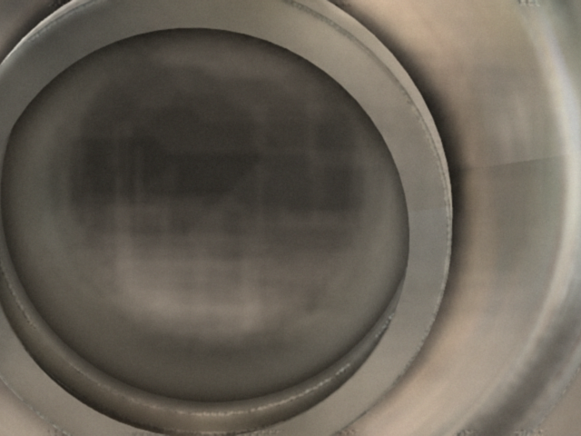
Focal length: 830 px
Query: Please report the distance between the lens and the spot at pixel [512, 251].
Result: 0.120 m
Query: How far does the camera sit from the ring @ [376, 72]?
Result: 0.096 m
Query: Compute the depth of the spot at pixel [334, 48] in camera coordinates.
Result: 0.095 m
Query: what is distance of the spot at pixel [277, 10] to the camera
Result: 0.094 m
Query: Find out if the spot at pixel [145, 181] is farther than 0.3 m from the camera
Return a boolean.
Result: false
